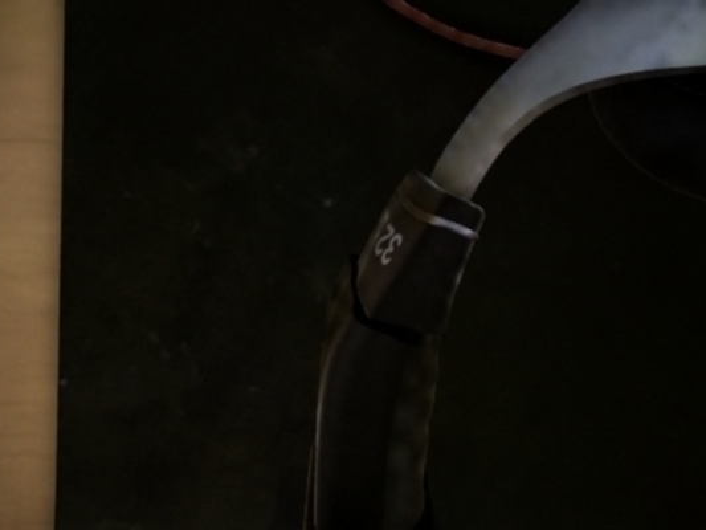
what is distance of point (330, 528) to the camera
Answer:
roughly 10.7 cm
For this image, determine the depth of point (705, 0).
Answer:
roughly 8.3 cm
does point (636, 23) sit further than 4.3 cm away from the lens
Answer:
yes
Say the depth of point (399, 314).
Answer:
roughly 10.0 cm
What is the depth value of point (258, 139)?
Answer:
roughly 24.3 cm
